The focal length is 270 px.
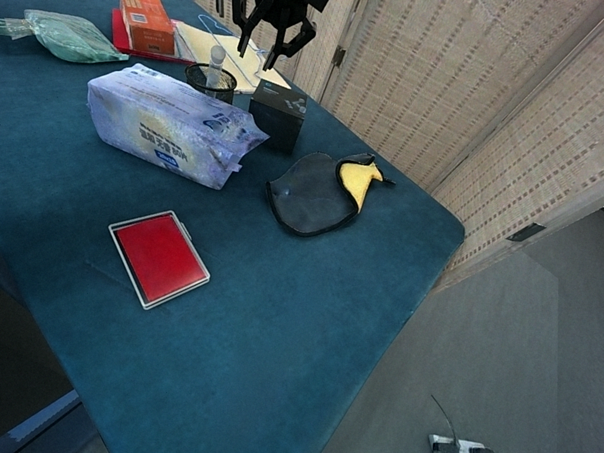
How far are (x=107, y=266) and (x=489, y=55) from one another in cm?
91.0

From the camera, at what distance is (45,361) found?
0.44m

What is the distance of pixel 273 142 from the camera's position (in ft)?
1.85

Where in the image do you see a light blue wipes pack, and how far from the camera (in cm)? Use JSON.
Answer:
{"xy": [174, 119], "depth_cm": 37.5}

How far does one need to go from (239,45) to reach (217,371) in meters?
0.47

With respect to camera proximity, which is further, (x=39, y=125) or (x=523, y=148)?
(x=523, y=148)

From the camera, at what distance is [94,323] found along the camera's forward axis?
289mm

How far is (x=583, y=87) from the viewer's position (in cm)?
52.5

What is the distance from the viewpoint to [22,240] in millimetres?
314

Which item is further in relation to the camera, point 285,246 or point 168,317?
point 285,246

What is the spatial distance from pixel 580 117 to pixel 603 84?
6.7 centimetres

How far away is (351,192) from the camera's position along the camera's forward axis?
53.9cm

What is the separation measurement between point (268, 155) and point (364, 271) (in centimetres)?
30.4

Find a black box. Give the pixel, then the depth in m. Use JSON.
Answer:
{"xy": [286, 114], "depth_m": 0.519}

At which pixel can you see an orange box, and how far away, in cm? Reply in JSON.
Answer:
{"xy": [150, 13], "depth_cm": 62.0}

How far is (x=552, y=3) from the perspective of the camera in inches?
22.64

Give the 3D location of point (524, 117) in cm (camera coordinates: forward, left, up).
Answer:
(67.5, -56.1, 27.6)

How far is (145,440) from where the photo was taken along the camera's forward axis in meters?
0.25

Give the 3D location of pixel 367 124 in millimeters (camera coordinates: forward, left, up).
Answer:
(850, -209, 323)

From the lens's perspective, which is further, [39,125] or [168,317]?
[39,125]
